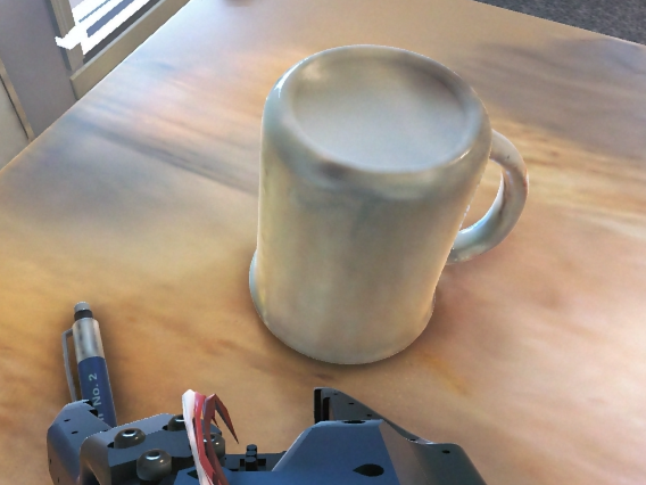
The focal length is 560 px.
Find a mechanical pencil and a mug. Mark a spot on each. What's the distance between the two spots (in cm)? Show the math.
Mechanical pencil: at (96, 360), depth ~ 21.0 cm
Mug: at (396, 166), depth ~ 15.7 cm
Offset in the image plane ~ 12.0 cm
Depth offset = 21.0 - 15.7 = 5.3 cm
Total distance = sqrt(offset in the image plane**2 + depth offset**2) = sqrt(12.0**2 + 5.3**2) = 13.1 cm
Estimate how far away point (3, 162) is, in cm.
116.9
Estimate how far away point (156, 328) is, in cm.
23.1
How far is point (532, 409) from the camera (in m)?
0.215
